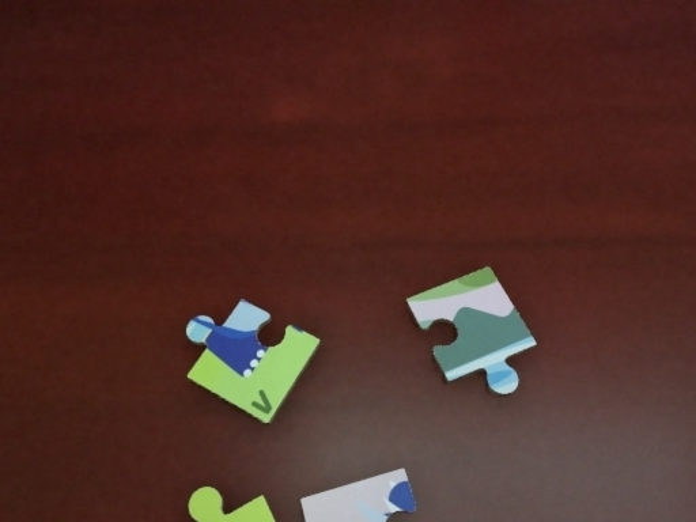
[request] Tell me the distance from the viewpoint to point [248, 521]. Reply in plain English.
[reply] The camera is 16.9 cm from point [248, 521].
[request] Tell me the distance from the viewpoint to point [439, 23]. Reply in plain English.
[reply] The camera is 26.7 cm from point [439, 23].
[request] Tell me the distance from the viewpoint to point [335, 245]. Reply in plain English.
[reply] The camera is 21.5 cm from point [335, 245].
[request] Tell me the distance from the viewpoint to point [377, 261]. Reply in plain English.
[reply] The camera is 21.1 cm from point [377, 261].
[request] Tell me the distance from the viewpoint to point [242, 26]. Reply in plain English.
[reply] The camera is 27.2 cm from point [242, 26].
